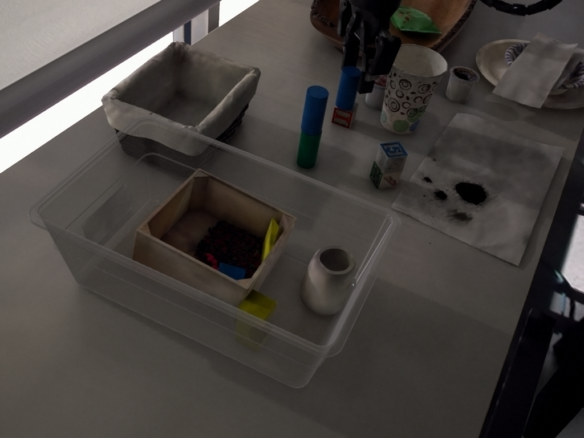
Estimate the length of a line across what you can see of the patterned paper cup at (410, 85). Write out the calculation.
Real size ~ 13.5 cm
Edges: (390, 131), (428, 47)
Size in the image = sqrt((428 - 390)**2 + (131 - 47)**2) = 92 px
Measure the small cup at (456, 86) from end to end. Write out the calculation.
Real size ~ 6.0 cm
Edges: (449, 99), (468, 67)
Size in the image = sqrt((468 - 449)**2 + (99 - 67)**2) = 37 px
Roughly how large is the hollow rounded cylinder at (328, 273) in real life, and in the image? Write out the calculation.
Real size ~ 8.1 cm
Edges: (317, 313), (337, 245)
Size in the image = sqrt((337 - 317)**2 + (313 - 245)**2) = 71 px
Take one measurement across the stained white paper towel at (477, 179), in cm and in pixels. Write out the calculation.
Real size ~ 17.7 cm
Edges: (424, 158), (541, 206)
Size in the image = sqrt((541 - 424)**2 + (206 - 158)**2) = 126 px
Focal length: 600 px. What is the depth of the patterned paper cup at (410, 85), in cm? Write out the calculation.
Depth = focal length * real size / size in the image = 600 * 13.5 / 92 = 88.0 cm
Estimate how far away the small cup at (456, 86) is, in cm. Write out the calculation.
Depth = focal length * real size / size in the image = 600 * 6.0 / 37 = 97.3 cm
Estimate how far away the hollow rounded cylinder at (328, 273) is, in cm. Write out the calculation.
Depth = focal length * real size / size in the image = 600 * 8.1 / 71 = 68.5 cm
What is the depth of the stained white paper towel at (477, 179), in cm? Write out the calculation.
Depth = focal length * real size / size in the image = 600 * 17.7 / 126 = 84.3 cm
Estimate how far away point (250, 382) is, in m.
0.61
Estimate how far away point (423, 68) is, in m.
0.93
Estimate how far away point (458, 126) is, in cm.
96.7
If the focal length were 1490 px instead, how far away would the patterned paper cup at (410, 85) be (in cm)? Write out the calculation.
Depth = focal length * real size / size in the image = 1490 * 13.5 / 92 = 218.6 cm
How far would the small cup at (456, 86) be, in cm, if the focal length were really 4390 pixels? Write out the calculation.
Depth = focal length * real size / size in the image = 4390 * 6.0 / 37 = 711.9 cm
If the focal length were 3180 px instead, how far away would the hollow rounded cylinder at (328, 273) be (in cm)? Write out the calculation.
Depth = focal length * real size / size in the image = 3180 * 8.1 / 71 = 362.8 cm
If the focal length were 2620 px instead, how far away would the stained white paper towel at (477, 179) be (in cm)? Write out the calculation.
Depth = focal length * real size / size in the image = 2620 * 17.7 / 126 = 368.0 cm
